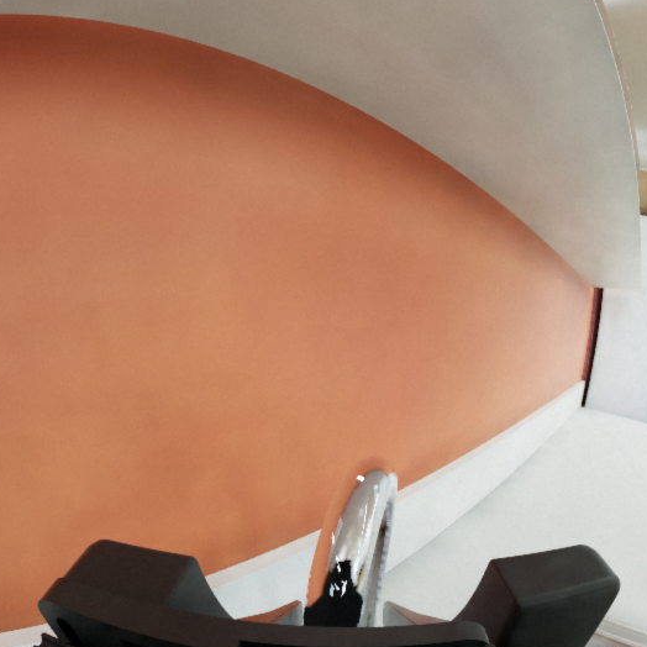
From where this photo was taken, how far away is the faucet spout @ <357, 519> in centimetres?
10.5
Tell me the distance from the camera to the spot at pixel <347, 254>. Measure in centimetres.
28.4
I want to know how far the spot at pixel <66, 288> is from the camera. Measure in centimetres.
15.8
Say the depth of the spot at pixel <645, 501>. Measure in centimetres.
43.5
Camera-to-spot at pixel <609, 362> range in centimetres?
108.8
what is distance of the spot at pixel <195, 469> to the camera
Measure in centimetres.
21.3
